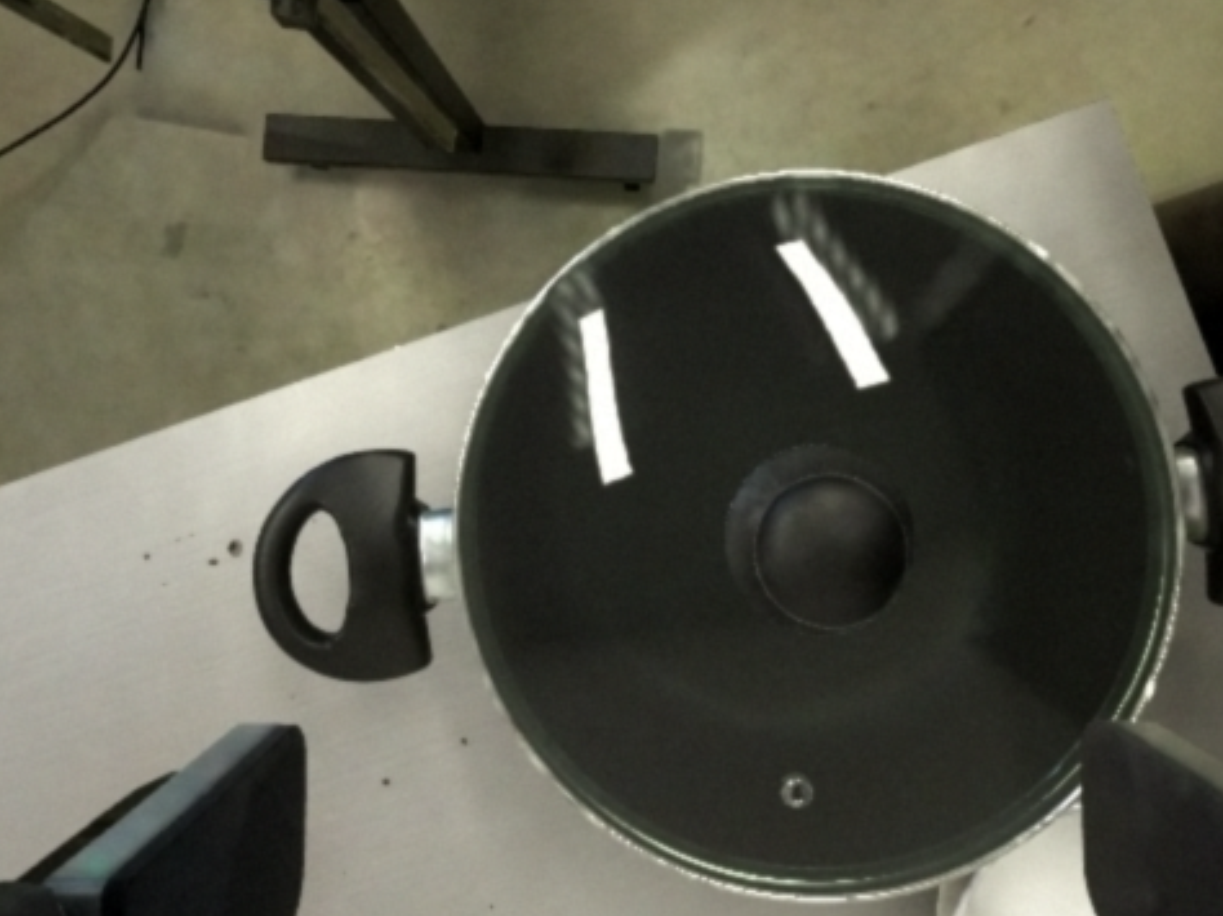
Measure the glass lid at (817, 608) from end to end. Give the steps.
Actual size ~ 24.6 cm
Edge pixels: (817, 170), (817, 902)
Apparent size = 902 - 170 = 732 px
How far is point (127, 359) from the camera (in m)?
1.374
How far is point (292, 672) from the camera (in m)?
0.431
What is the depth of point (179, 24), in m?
1.395
